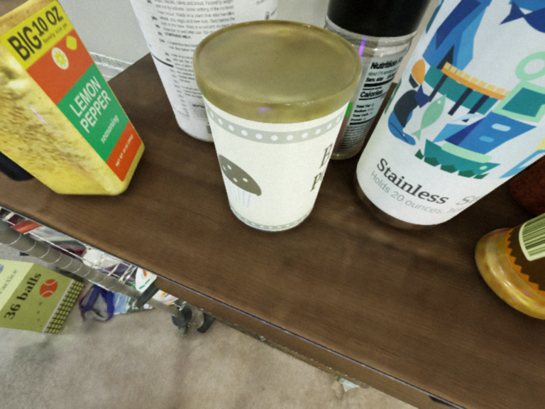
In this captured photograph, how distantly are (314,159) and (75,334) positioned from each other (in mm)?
1426

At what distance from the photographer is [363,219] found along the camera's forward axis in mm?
168

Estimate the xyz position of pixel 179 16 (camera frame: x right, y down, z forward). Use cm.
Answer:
(-5.4, -10.8, 12.8)

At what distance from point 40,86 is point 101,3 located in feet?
1.751

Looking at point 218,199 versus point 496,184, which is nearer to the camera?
point 496,184

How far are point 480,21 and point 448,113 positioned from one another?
0.100 ft

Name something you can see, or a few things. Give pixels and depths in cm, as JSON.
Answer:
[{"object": "green cardboard box", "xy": [38, 300], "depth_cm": 91.7}, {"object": "small can", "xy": [269, 194], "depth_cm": 12.0}]

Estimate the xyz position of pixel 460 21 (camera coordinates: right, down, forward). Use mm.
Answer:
(68, -66, 80)

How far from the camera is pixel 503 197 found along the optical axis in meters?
0.183

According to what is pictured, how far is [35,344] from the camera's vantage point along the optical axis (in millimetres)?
986

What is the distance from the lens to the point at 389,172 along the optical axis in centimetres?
13.4

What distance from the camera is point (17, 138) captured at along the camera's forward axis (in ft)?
0.403

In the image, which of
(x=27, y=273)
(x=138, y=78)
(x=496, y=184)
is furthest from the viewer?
(x=27, y=273)

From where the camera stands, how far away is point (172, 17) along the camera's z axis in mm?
129

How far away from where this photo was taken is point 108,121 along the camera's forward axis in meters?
0.151

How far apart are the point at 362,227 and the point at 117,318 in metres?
1.308

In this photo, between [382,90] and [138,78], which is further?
[138,78]

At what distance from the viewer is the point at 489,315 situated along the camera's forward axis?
0.443 ft
